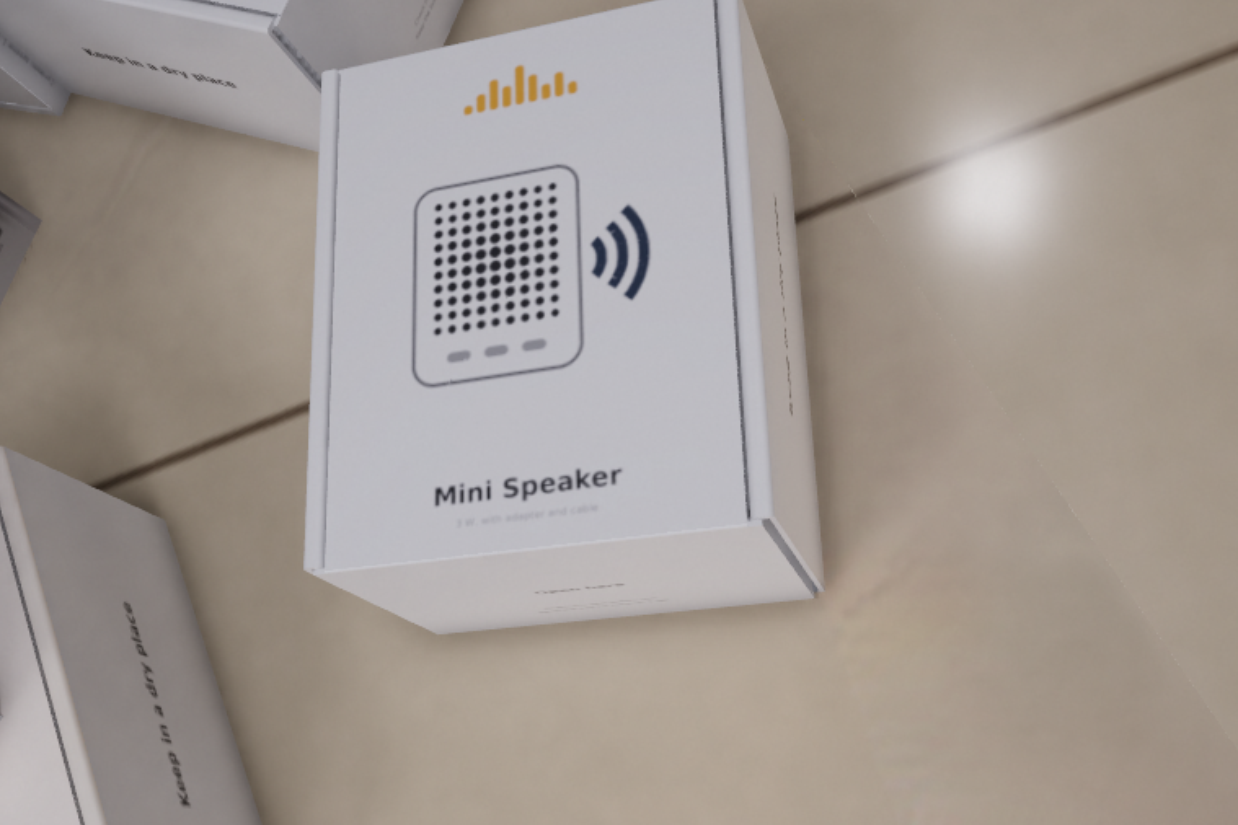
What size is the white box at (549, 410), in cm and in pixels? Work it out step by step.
Actual size ≈ 17.5 cm
Edges: (519, 31), (567, 621)
Size in the image = sqrt((567 - 519)^2 + (621 - 31)^2) = 592 px
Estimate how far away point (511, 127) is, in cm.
40.1
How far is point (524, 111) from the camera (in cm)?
40.2
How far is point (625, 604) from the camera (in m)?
0.423
